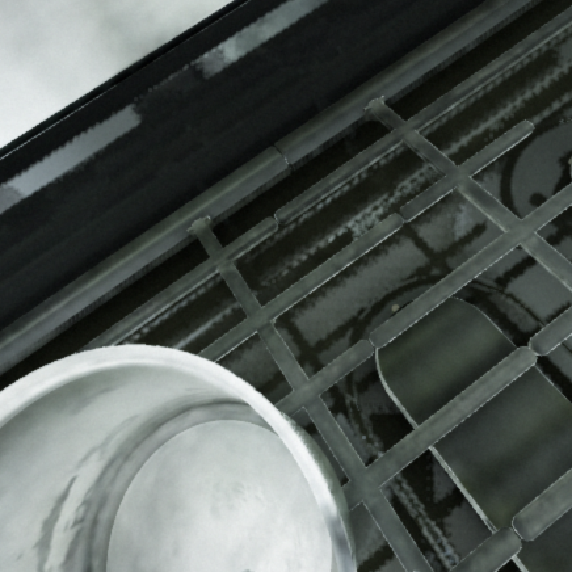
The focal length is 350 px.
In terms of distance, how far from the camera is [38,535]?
0.165 metres

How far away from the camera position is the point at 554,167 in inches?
9.54

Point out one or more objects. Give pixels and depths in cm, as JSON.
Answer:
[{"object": "stove", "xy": [488, 556], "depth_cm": 13.4}]

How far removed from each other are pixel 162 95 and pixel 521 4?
264 millimetres

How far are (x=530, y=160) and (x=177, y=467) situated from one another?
1.034 feet

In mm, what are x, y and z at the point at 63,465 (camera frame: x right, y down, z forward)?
(-94, 78, 167)

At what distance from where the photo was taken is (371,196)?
0.263 meters

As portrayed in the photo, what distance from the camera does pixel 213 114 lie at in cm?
24.1

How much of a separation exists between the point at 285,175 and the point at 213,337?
13.0cm

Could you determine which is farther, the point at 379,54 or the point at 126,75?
the point at 379,54

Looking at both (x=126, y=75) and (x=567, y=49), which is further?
(x=567, y=49)

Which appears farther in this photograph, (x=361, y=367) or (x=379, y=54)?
(x=379, y=54)

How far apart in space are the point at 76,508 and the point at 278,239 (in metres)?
0.192

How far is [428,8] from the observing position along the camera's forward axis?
25.2cm

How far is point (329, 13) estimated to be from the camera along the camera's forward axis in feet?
0.746

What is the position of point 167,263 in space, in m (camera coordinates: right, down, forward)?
(-0.086, -0.017, 0.283)

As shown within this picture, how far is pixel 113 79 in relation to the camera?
0.615ft

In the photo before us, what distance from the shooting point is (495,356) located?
18.6 cm
